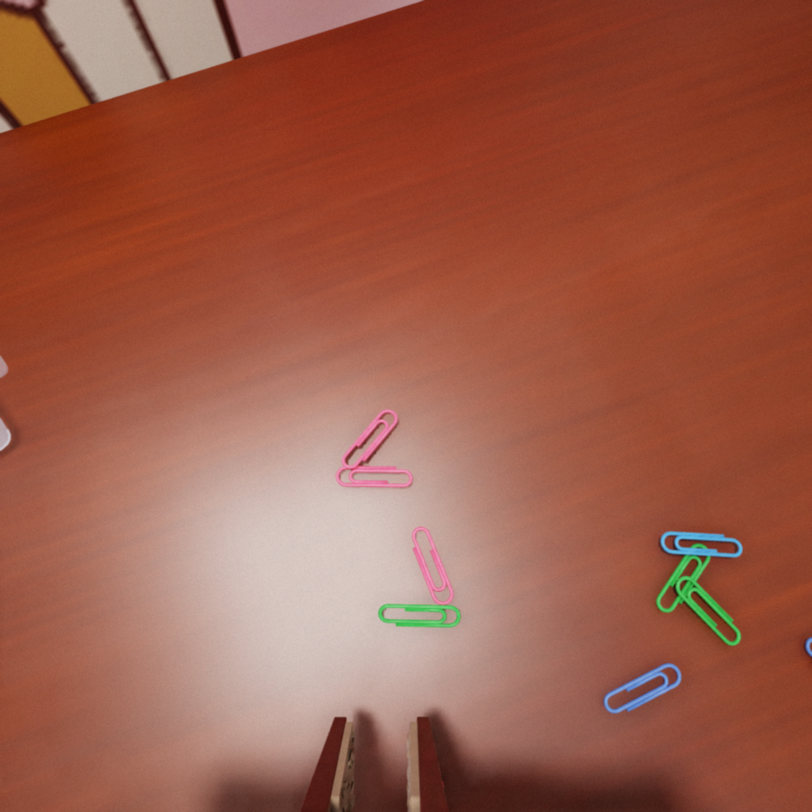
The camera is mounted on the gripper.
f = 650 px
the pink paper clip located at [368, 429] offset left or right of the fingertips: left 0.3 inches
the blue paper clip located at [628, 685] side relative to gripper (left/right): right
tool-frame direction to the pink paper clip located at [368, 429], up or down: up
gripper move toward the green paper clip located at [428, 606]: right 0.6 inches / up 1.4 inches / forward 1.2 inches
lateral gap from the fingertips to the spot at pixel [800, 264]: right 6.5 inches
